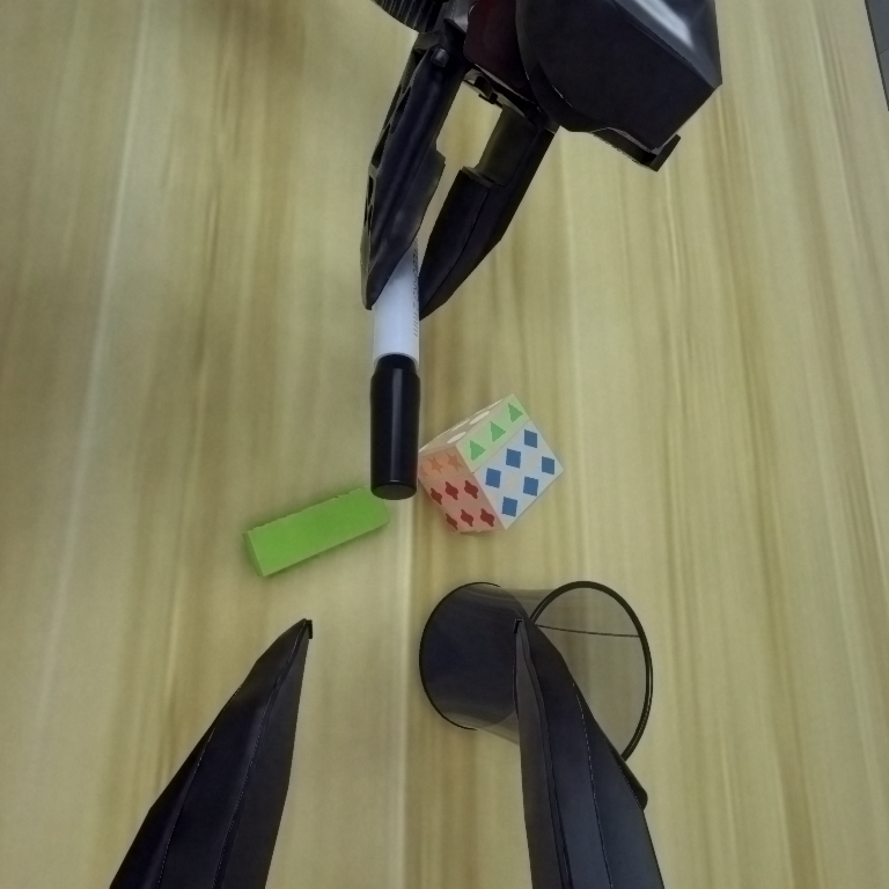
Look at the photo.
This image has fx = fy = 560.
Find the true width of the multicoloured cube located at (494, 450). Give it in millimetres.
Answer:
Approximately 75 millimetres
